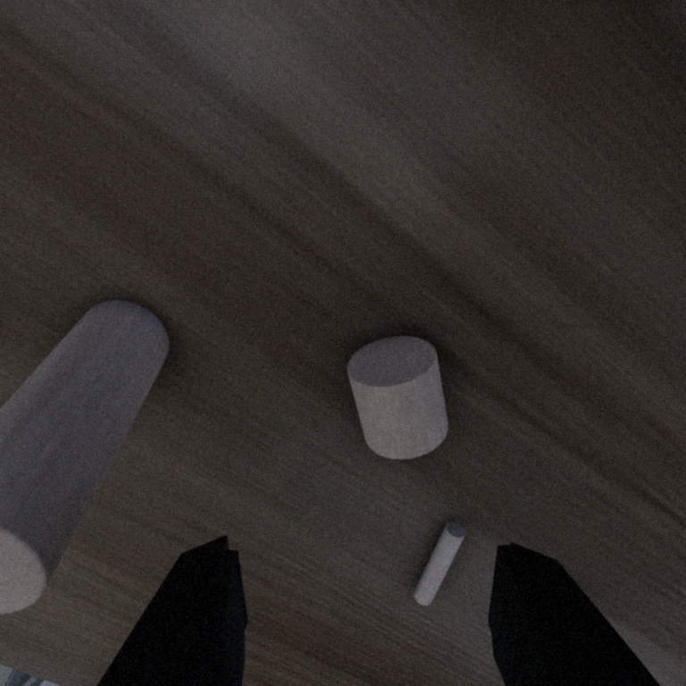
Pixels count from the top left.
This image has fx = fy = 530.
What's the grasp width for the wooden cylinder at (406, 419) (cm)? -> 2.8 centimeters
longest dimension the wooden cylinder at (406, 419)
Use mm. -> 41 millimeters
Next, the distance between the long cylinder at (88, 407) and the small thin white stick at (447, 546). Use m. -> 0.159 meters
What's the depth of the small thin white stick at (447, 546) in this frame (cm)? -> 22.5 centimeters
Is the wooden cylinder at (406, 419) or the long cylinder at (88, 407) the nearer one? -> the long cylinder
